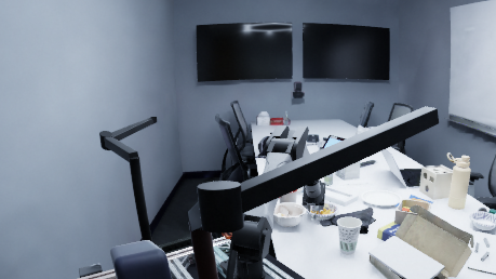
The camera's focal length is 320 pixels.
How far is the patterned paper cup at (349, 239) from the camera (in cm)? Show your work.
True span ≈ 13.7 cm
Edges: (349, 217), (349, 255)
Span in pixels = 255 - 217 = 38 px
Distance = focal length · true span / span in pixels = 320 · 13.7 / 38 = 115.4 cm
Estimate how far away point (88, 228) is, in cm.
155.6
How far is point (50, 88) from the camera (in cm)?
120.2
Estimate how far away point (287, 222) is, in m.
1.276
